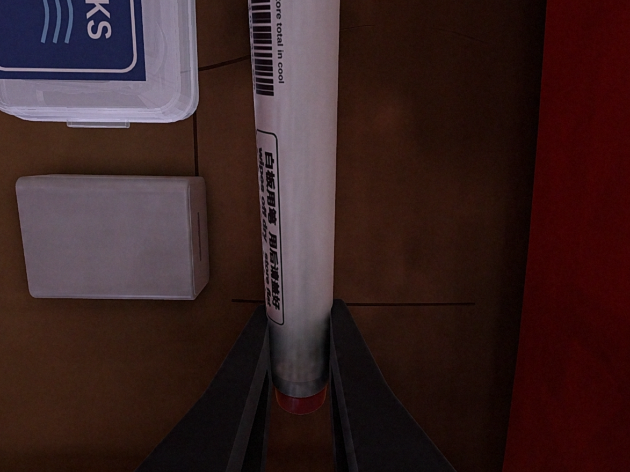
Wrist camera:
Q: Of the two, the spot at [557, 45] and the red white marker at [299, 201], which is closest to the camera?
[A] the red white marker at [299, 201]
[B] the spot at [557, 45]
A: A
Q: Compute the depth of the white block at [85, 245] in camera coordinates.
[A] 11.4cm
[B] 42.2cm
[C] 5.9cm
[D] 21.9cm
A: A
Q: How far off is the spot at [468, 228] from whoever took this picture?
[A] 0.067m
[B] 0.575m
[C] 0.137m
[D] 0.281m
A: C
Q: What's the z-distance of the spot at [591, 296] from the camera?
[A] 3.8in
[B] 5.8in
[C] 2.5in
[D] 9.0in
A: A
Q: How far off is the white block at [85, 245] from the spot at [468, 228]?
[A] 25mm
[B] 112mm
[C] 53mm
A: B
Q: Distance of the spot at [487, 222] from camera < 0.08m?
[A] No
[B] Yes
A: A
